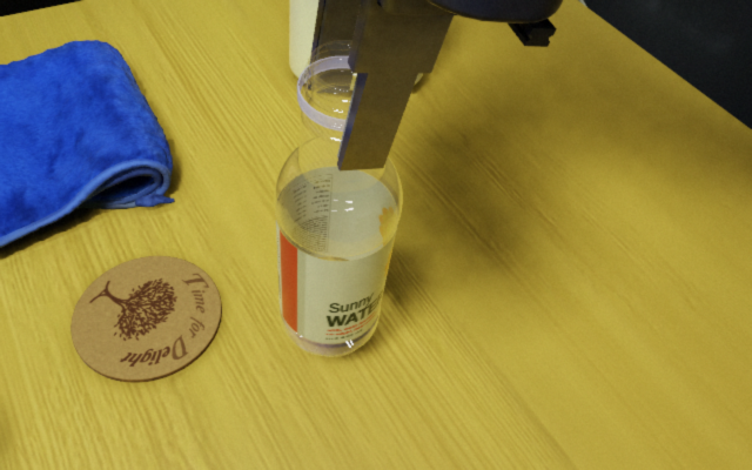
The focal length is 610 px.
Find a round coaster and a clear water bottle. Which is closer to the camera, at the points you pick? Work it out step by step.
Round coaster: pixel (160, 329), depth ≈ 39.5 cm
Clear water bottle: pixel (316, 203), depth ≈ 26.7 cm
Comparison: 26.7 < 39.5
Answer: clear water bottle
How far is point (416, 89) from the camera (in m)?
0.584
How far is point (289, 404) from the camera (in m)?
0.377
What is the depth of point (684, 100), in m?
0.616
